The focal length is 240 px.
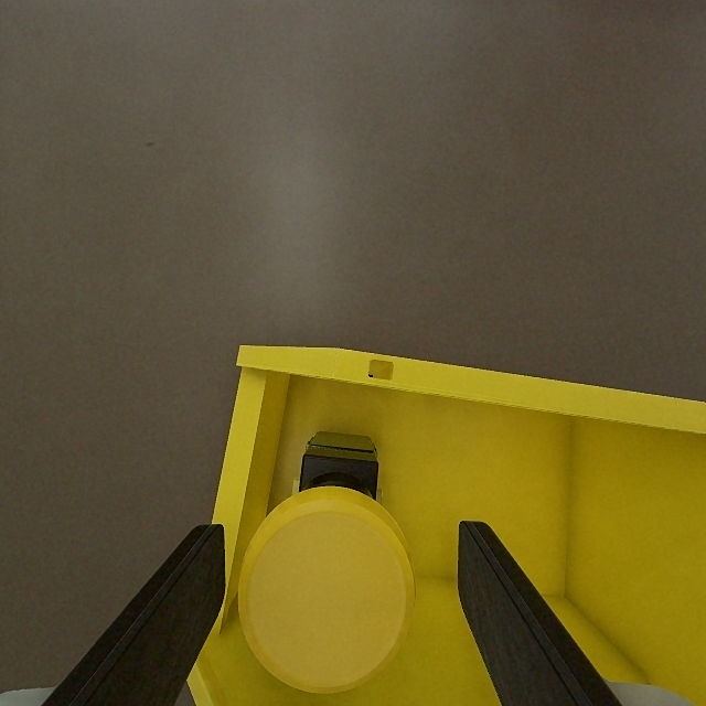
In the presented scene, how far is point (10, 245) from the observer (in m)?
0.14

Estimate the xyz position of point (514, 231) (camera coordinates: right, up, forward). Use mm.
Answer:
(100, 75, 149)

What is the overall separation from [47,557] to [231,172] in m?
0.24

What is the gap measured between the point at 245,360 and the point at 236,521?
0.06 meters

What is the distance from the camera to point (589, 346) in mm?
142

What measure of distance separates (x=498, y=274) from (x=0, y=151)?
315mm

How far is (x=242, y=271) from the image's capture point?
144 millimetres

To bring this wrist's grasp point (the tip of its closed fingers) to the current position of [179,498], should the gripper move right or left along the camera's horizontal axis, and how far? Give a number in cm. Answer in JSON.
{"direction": "left", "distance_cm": 9.1}

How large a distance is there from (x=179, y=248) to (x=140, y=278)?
2.8cm

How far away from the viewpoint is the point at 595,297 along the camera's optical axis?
0.14m

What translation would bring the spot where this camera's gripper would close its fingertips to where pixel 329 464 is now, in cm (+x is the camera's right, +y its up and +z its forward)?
(-0.6, 1.1, 2.2)

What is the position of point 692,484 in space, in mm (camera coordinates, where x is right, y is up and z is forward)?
(120, -47, 86)

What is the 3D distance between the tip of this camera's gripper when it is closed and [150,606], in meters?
0.04

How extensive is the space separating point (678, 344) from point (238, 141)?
0.29m

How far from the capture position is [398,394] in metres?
0.13

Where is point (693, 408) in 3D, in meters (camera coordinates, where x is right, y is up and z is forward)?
(0.086, -0.014, 0.061)

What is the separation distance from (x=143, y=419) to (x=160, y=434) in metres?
0.01

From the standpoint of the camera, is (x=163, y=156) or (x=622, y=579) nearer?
(x=622, y=579)

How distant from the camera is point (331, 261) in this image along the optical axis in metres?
0.15

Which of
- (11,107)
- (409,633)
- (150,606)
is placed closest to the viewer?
(150,606)

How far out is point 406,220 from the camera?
0.489 ft

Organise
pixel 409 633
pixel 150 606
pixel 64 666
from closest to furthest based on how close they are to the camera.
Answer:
pixel 150 606 < pixel 409 633 < pixel 64 666

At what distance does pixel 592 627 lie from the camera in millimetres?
108

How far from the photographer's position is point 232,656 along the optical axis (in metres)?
0.08

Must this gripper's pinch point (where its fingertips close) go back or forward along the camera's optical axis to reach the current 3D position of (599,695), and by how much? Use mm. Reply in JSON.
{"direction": "back", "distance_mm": 36}

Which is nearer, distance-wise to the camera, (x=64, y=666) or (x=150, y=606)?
(x=150, y=606)

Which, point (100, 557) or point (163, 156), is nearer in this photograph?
point (100, 557)
